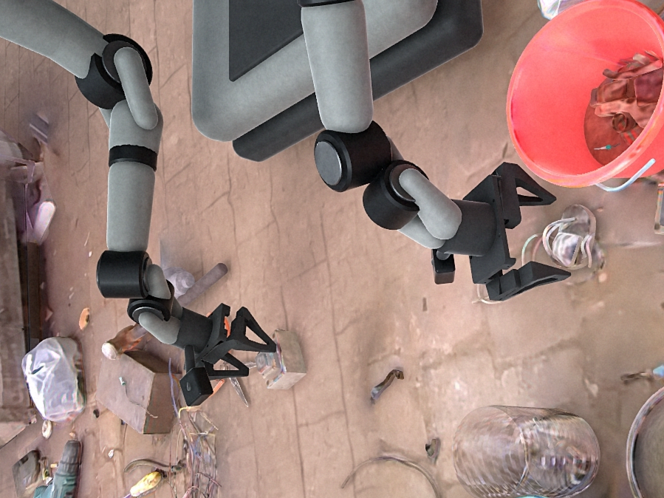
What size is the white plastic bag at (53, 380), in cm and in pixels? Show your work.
Real size: about 18.8 cm
Endpoints: (50, 337), (57, 421)
Size in the image = sqrt((57 - 50)^2 + (421 - 337)^2) = 84 px
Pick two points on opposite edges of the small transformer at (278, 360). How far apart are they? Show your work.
Real size: about 9.2 cm
Endpoints: (271, 332), (286, 389)
Size in the image = sqrt((286 - 271)^2 + (389 - 332)^2) = 59 px
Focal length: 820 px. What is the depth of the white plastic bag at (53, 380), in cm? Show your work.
Depth = focal length * real size / size in the image = 820 * 18.8 / 84 = 183.5 cm
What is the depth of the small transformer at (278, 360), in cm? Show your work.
Depth = focal length * real size / size in the image = 820 * 9.2 / 59 = 127.9 cm
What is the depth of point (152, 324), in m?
1.10
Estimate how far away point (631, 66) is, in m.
0.86
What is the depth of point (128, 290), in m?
1.06
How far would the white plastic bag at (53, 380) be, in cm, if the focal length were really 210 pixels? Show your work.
Depth = focal length * real size / size in the image = 210 * 18.8 / 84 = 47.0 cm
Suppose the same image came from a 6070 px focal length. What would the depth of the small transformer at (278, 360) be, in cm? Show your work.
Depth = focal length * real size / size in the image = 6070 * 9.2 / 59 = 946.5 cm
